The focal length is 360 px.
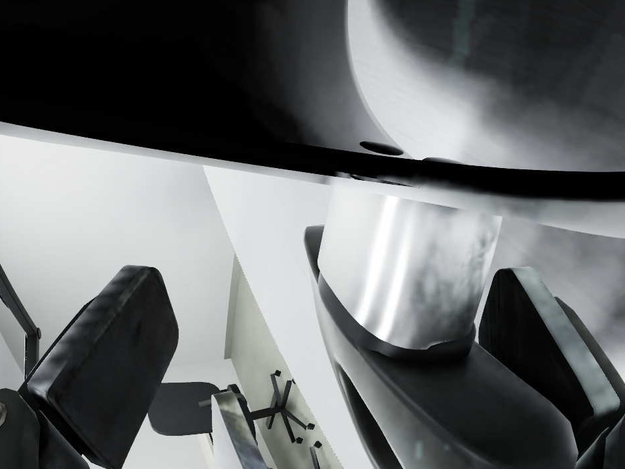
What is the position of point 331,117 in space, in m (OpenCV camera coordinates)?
(0.005, -0.030, 0.089)

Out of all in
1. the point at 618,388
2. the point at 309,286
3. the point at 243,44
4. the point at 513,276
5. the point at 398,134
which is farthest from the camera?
the point at 309,286

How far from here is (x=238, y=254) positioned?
33.0cm

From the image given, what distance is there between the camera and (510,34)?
82 millimetres

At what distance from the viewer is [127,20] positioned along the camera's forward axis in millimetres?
88

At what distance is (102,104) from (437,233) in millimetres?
58

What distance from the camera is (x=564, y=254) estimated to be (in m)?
0.08

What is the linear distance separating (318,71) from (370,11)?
0.196 ft

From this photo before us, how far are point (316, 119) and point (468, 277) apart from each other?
5.8 cm

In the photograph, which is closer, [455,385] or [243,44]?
[455,385]

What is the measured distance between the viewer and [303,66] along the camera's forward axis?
0.11 m

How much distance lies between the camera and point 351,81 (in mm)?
114

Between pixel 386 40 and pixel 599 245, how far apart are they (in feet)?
0.37

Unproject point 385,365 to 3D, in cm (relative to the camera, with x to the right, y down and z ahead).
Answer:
(0.9, 1.7, 4.3)

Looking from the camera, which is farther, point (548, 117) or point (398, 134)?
point (398, 134)

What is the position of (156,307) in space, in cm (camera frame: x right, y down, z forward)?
(-3.2, 1.5, 6.8)

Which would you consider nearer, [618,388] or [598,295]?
[618,388]

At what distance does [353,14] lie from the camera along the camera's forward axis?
0.15 m

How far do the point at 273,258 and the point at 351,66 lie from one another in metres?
0.16

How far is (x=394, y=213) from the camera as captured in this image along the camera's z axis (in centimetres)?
4.1

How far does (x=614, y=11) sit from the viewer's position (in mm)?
53

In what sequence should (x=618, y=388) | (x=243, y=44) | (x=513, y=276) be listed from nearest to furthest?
(x=618, y=388) → (x=513, y=276) → (x=243, y=44)

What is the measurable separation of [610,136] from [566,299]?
0.142 feet
